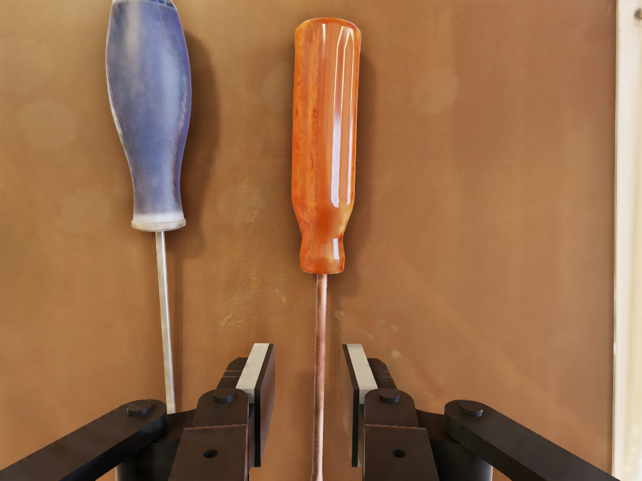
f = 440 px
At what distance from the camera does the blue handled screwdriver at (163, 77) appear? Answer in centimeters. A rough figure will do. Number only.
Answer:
14
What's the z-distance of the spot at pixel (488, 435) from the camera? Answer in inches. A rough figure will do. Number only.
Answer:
4
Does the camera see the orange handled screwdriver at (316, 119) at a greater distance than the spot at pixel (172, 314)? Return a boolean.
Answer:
false
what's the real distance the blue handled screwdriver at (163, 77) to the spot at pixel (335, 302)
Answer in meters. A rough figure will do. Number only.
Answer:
0.10
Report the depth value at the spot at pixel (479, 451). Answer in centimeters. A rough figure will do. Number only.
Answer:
9
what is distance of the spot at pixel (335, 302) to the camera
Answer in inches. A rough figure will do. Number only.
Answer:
7
